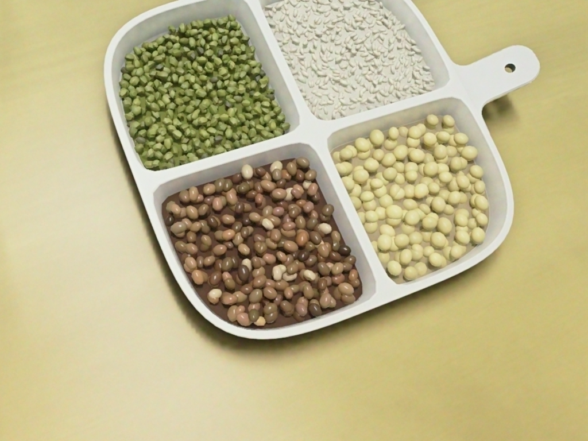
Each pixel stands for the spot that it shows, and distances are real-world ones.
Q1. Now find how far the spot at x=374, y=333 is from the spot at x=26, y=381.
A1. 14.1 centimetres

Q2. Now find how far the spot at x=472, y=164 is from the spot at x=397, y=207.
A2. 5.0 centimetres

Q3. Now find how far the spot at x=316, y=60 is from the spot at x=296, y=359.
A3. 14.0 centimetres

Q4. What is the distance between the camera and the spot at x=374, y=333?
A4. 29.3 centimetres

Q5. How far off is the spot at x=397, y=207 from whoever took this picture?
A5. 30.0 centimetres

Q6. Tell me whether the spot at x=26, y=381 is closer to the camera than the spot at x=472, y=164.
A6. yes

